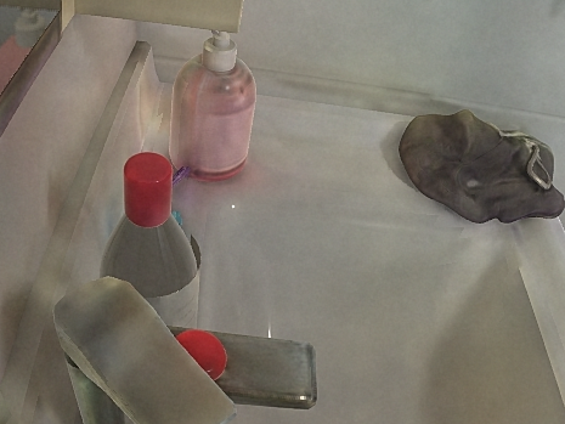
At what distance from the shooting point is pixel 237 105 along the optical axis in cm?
51.8

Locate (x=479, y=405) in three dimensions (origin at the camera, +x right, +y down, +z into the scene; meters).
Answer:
(0.184, 0.189, 0.535)

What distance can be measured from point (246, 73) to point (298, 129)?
0.142 meters

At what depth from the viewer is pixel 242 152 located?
1.858 ft

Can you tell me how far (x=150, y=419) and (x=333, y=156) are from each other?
1.442 feet

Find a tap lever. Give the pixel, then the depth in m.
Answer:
[137, 356], 0.255 m

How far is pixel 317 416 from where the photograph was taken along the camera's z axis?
558mm

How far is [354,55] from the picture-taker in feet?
2.067

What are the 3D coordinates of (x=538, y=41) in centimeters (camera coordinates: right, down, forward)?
(28.7, -18.9, 61.0)

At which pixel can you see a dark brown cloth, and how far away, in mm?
(480, 188), 595 mm

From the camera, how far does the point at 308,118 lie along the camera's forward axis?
2.145 ft

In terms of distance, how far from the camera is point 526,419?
1.567ft

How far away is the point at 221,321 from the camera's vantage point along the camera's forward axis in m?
0.537

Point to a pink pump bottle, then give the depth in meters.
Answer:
(216, 148), 0.542 meters

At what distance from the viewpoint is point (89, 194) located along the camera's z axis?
44.9cm
